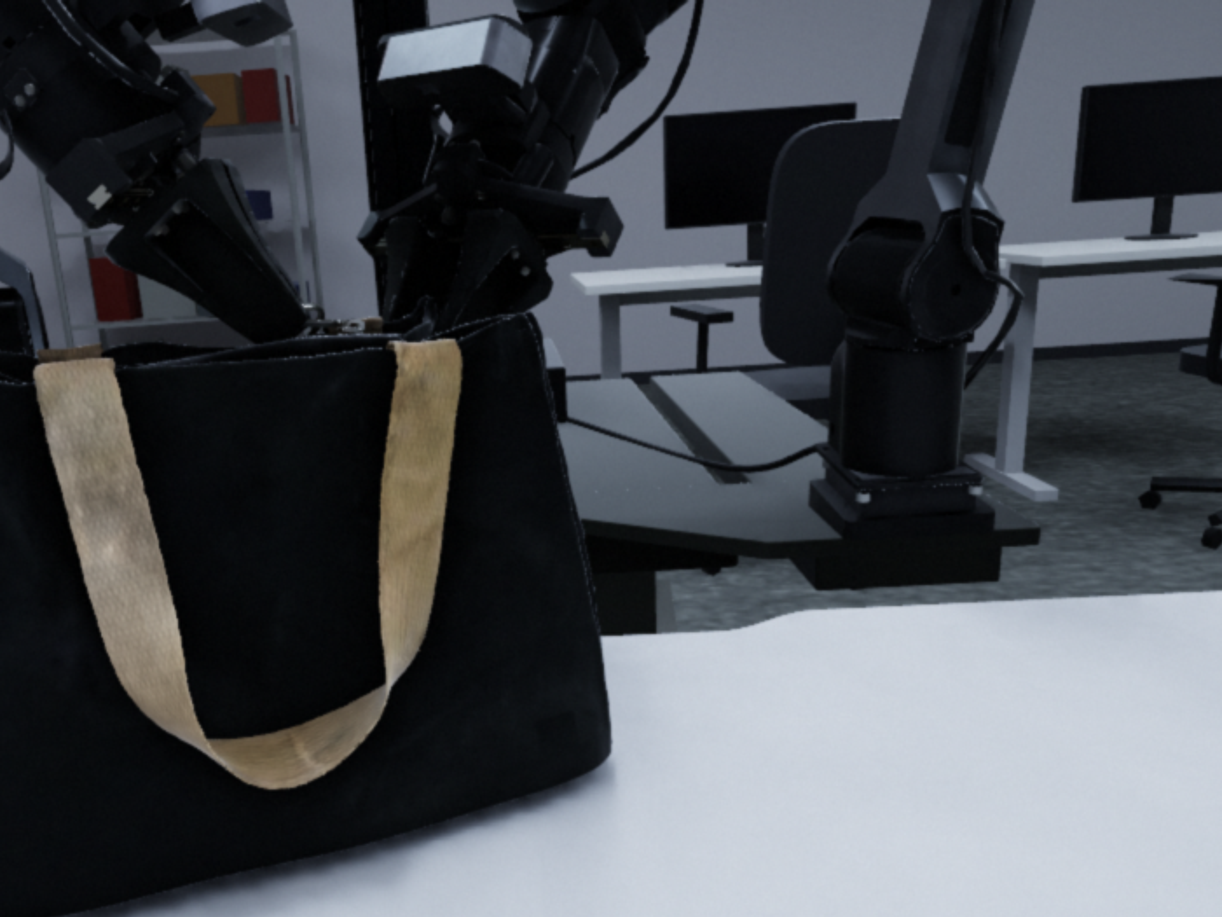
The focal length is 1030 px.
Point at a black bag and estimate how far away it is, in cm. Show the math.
Pixel: (247, 537)
Edges: (224, 347), (290, 862)
Size in the image = sqrt((290 - 224)^2 + (862 - 347)^2) = 519 px
Real size: about 19.0 cm
Depth = focal length * real size / size in the image = 1030 * 19.0 / 519 = 37.7 cm
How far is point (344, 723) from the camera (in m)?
0.38
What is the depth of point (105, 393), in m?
0.35
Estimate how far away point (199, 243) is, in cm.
41.0
